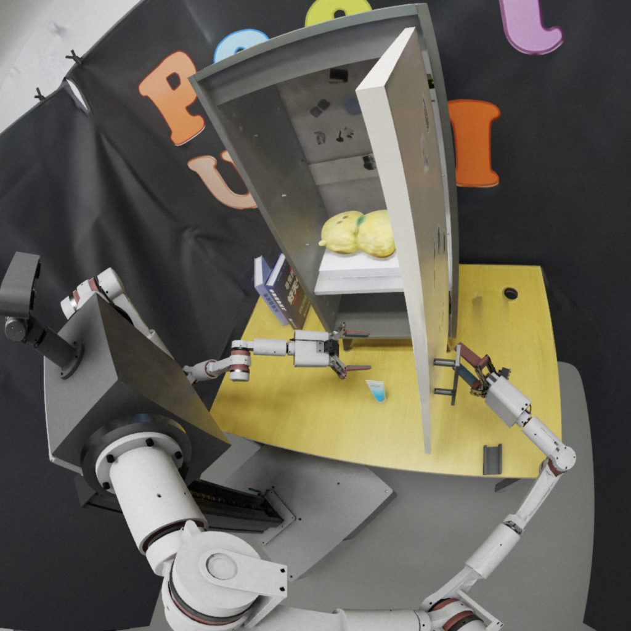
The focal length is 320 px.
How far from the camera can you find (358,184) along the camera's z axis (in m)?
0.879

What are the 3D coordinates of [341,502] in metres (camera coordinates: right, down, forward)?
(0.102, 0.732, 1.115)

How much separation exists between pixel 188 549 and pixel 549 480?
1.979 feet

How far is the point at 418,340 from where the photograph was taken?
0.300 metres

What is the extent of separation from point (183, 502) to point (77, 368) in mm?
255

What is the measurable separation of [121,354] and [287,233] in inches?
18.39

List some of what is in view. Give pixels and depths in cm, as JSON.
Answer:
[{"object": "grey cabinet", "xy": [374, 108], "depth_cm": 13.6}, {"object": "yellow plush toy", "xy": [350, 237], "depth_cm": 80.2}, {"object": "white cabinet shelf", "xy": [366, 284], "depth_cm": 82.8}]

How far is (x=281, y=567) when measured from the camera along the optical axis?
0.239 m

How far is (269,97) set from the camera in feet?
2.112

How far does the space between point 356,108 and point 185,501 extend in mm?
858

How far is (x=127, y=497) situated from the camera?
0.286 metres

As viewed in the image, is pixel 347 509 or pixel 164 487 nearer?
pixel 164 487

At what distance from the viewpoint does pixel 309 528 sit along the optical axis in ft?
3.555

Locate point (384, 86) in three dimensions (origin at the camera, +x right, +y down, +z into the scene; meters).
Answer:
(0.033, -0.109, 0.124)

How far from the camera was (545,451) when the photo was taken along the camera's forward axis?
446mm

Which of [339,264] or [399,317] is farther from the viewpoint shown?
[399,317]

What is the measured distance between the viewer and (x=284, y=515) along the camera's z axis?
1131 millimetres

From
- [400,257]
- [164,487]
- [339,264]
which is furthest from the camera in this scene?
[339,264]
